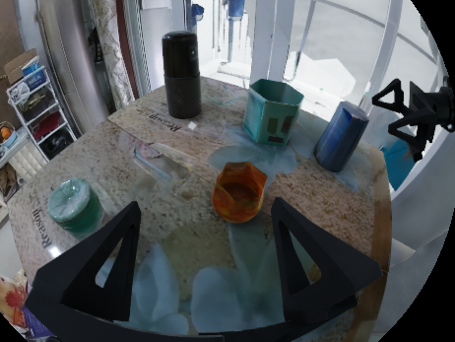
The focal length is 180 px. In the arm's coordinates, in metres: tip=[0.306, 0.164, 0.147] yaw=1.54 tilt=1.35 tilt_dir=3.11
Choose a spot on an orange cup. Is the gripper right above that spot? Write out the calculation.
Orange cup: at (240, 187)
Spot straight below the gripper: (205, 249)
Offset right in the image ~ 0.053 m
Offset up in the image ~ 0.090 m
Image right, in the arm's axes = (cos(yaw), sin(yaw)) = (cos(1.54), sin(1.54)) = (0.031, 1.000)
Image up, in the arm's axes = (-sin(yaw), cos(yaw)) = (-1.000, 0.031)
Move = offset right * image right + offset up * image up = 0.053 * (0.031, 1.000) + 0.090 * (-1.000, 0.031) = (-0.088, 0.056) m
Goal = tip + move = (0.306, 0.164) + (-0.088, 0.056) = (0.218, 0.220) m
Length of the move = sqrt((-0.088)**2 + 0.056**2) = 0.104 m
Lined up (within 0.02 m)? 0.104 >= 0.02, so no
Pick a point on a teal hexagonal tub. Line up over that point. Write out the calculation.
Teal hexagonal tub: at (273, 117)
Spot straight below the gripper: (205, 249)
Offset right in the image ~ 0.115 m
Offset up in the image ~ 0.184 m
Image right, in the arm's axes = (cos(yaw), sin(yaw)) = (cos(1.54), sin(1.54)) = (0.031, 1.000)
Image up, in the arm's axes = (-sin(yaw), cos(yaw)) = (-1.000, 0.031)
Move = offset right * image right + offset up * image up = 0.115 * (0.031, 1.000) + 0.184 * (-1.000, 0.031) = (-0.180, 0.121) m
Goal = tip + move = (0.306, 0.164) + (-0.180, 0.121) = (0.126, 0.285) m
Length of the move = sqrt((-0.180)**2 + 0.121**2) = 0.217 m
Lined up to begin with (within 0.02 m)? 0.217 >= 0.02, so no
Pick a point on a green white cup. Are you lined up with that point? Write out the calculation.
Green white cup: at (81, 206)
Spot straight below the gripper: (205, 249)
Offset right in the image ~ -0.126 m
Offset up in the image ~ 0.012 m
Image right, in the arm's axes = (cos(yaw), sin(yaw)) = (cos(1.54), sin(1.54)) = (0.031, 1.000)
Image up, in the arm's axes = (-sin(yaw), cos(yaw)) = (-1.000, 0.031)
Move = offset right * image right + offset up * image up = -0.126 * (0.031, 1.000) + 0.012 * (-1.000, 0.031) = (-0.016, -0.126) m
Goal = tip + move = (0.306, 0.164) + (-0.016, -0.126) = (0.290, 0.038) m
Length of the move = sqrt((-0.016)**2 + (-0.126)**2) = 0.127 m
Lined up (within 0.02 m)? 0.127 >= 0.02, so no
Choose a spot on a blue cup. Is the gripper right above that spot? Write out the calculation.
Blue cup: at (344, 135)
Spot straight below the gripper: (205, 249)
Offset right in the image ~ 0.227 m
Offset up in the image ~ 0.125 m
Image right, in the arm's axes = (cos(yaw), sin(yaw)) = (cos(1.54), sin(1.54)) = (0.031, 1.000)
Image up, in the arm's axes = (-sin(yaw), cos(yaw)) = (-1.000, 0.031)
Move = offset right * image right + offset up * image up = 0.227 * (0.031, 1.000) + 0.125 * (-1.000, 0.031) = (-0.118, 0.231) m
Goal = tip + move = (0.306, 0.164) + (-0.118, 0.231) = (0.188, 0.395) m
Length of the move = sqrt((-0.118)**2 + 0.231**2) = 0.259 m
Lined up (within 0.02 m)? 0.259 >= 0.02, so no
